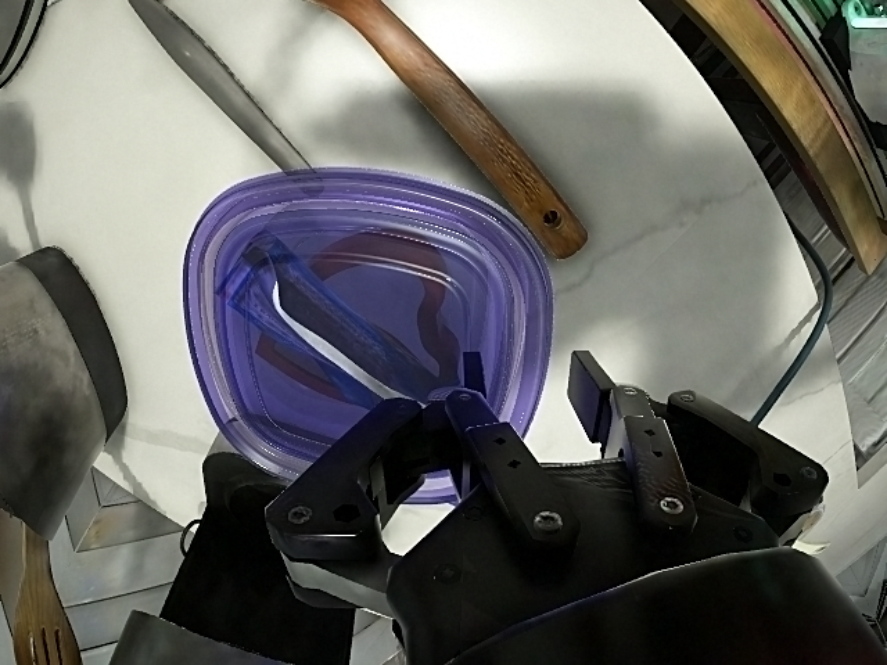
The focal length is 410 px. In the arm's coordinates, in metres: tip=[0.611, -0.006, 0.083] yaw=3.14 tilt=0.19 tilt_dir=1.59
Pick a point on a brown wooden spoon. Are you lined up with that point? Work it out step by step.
Brown wooden spoon: at (516, 183)
Going straight down, the gripper lands at: (522, 364)
Error right in the picture ≈ 0.002 m
Error up in the picture ≈ 0.064 m
Picture right, in the arm's axes = (cos(yaw), sin(yaw)) = (cos(3.14), sin(3.14)) = (-1.000, 0.002)
Picture up, in the arm's axes = (-sin(yaw), cos(yaw)) = (-0.002, -1.000)
Move = error right × picture right + error up × picture up = 0.002 × (-1.000, 0.002) + 0.064 × (-0.002, -1.000) = (-0.002, -0.064) m
New position = tip + move = (0.611, -0.006) + (-0.002, -0.064) = (0.609, -0.070) m
Length of the move = √((-0.002)² + (-0.064)²) = 0.064 m
Lined up (within 0.02 m)? 0.064 ≥ 0.02, so no
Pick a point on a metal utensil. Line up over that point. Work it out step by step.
Metal utensil: at (167, 32)
Going straight down, the gripper lands at: (522, 364)
Error right in the picture ≈ -0.181 m
Error up in the picture ≈ 0.167 m
Picture right, in the arm's axes = (cos(yaw), sin(yaw)) = (cos(3.14), sin(3.14)) = (-1.000, 0.002)
Picture up, in the arm's axes = (-sin(yaw), cos(yaw)) = (-0.002, -1.000)
Move = error right × picture right + error up × picture up = -0.181 × (-1.000, 0.002) + 0.167 × (-0.002, -1.000) = (0.181, -0.167) m
New position = tip + move = (0.611, -0.006) + (0.181, -0.167) = (0.792, -0.173) m
Length of the move = √(0.181² + (-0.167)²) = 0.246 m
Already lined up (within 0.02 m)? 0.246 ≥ 0.02, so no
